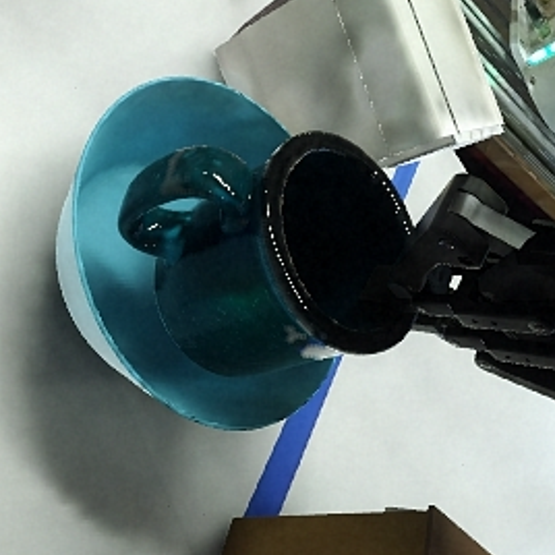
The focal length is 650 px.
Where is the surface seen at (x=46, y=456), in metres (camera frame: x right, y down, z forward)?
(-0.101, 0.077, 0.300)

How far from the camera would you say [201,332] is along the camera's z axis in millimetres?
303

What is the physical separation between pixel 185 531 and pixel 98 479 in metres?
0.057

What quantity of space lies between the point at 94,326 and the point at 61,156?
11.6 centimetres

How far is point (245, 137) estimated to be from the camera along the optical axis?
37.0 centimetres

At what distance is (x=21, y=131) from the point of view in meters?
0.322

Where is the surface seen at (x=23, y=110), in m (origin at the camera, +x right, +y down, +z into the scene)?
(-0.129, -0.085, 0.325)

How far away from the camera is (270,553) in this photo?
33.3 cm

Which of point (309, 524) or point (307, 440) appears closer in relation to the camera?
point (309, 524)

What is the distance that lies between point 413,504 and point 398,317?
0.246 meters

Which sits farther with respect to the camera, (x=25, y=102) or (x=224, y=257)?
(x=25, y=102)

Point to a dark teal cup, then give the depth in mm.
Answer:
(228, 259), 277 mm

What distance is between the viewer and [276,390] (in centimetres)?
34.0

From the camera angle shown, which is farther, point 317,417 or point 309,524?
point 317,417

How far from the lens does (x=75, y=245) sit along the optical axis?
25.4 cm

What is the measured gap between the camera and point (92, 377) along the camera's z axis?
324 millimetres

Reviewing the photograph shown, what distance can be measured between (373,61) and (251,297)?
178 mm

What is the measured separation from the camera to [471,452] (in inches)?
22.27
